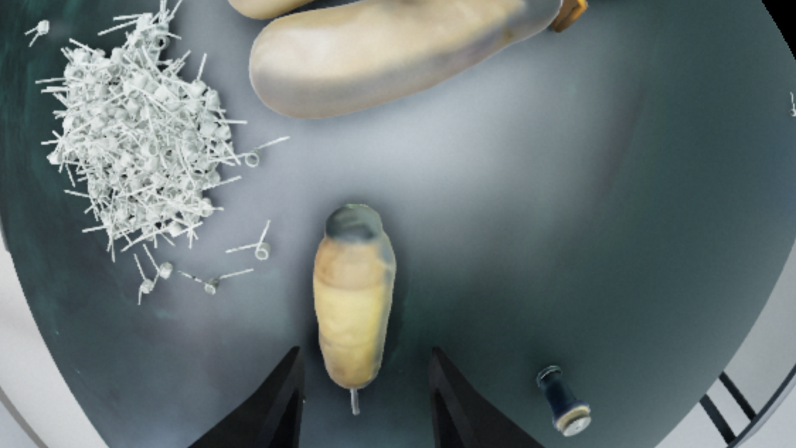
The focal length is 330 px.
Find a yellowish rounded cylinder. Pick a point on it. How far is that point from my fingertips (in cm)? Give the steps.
Where the fingertips would meet: pixel (366, 358), depth ≈ 12.3 cm
Yellowish rounded cylinder: pixel (347, 343), depth ≈ 10.1 cm
Ahead = object depth - fingertip depth = 10.1 - 12.3 = -2.2 cm
Right of the fingertips ≈ -0.6 cm
Down from the fingertips ≈ -1.1 cm
Straight-line distance = √(ahead² + right² + down²) = √((-2.2)² + (-0.6)² + (-1.1)²) = 2.5 cm
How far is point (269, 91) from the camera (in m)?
0.062
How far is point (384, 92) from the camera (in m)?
0.065
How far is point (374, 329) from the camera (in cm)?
10.1
